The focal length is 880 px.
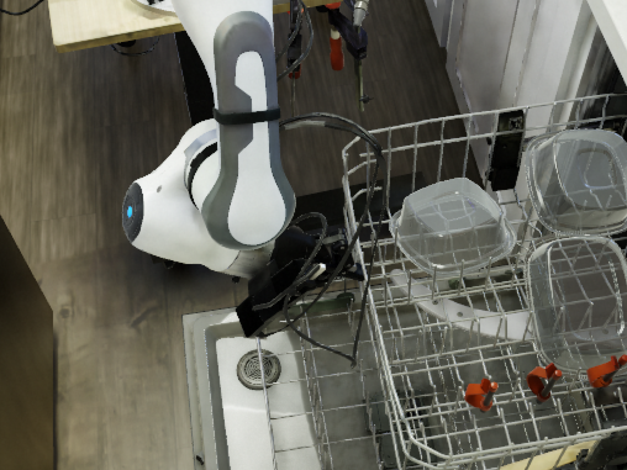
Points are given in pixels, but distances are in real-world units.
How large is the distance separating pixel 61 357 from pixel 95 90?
76.5 cm

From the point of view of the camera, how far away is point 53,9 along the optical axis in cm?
136.0

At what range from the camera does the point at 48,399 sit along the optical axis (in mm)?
1724

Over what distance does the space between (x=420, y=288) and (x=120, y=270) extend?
0.876m

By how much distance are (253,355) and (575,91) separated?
29.83 inches

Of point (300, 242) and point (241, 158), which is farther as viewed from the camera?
point (300, 242)

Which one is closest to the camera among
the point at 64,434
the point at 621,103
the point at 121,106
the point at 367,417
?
the point at 621,103

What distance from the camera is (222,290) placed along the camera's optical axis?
197.9cm

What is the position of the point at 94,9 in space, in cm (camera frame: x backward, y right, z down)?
(-135.8, -33.4, -34.4)

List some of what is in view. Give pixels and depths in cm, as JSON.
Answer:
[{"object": "clear container", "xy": [468, 212], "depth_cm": 132.4}, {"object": "cabinet door", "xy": [440, 19], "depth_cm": 216.0}]

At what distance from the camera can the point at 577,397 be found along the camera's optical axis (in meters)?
1.610

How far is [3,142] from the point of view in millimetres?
2235

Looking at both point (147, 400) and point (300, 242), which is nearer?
point (300, 242)

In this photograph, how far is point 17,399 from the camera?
1516 millimetres

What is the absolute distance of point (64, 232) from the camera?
2081 mm

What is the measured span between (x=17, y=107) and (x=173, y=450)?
1040 millimetres

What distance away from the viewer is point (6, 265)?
61.88 inches

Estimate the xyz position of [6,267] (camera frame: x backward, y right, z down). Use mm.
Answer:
(-1570, -540, 57)
